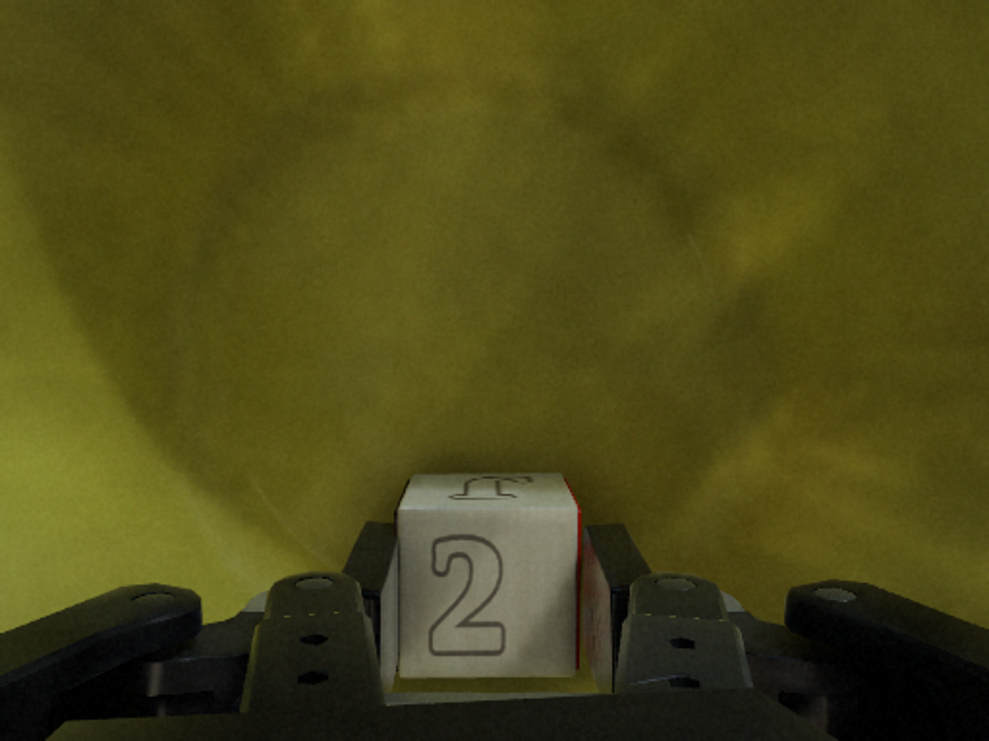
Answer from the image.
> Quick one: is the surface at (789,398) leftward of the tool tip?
No
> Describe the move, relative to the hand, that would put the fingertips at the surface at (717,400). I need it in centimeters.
4.4 to the right / 3.0 up / 1.9 forward
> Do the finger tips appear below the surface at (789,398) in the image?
Yes
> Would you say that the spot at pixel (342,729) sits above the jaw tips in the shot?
No
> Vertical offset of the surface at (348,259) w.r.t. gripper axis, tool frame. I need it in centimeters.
5.8 up
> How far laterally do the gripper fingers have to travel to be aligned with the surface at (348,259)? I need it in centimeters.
2.9 to the left
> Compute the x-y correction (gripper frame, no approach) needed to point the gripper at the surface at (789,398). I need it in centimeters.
5.5 to the right / 3.1 up
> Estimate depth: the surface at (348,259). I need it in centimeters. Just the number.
17.5
